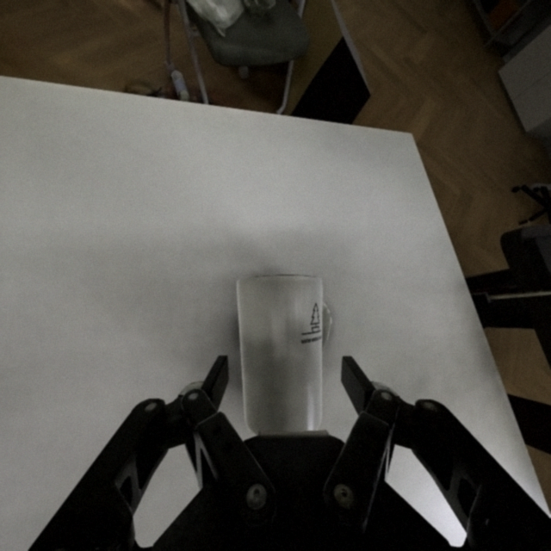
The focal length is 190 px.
What's the distance from my viewpoint to the white cup near (294, 325)? (in cm)
14.9 cm
What's the distance from my viewpoint to the gray chair near (247, 33)? (in cm)
73.3 cm
What's the distance from my viewpoint to the point at (40, 30)? (in cm)
95.4 cm
What's the distance from my viewpoint to the point at (150, 252)? (in cm)
20.7 cm
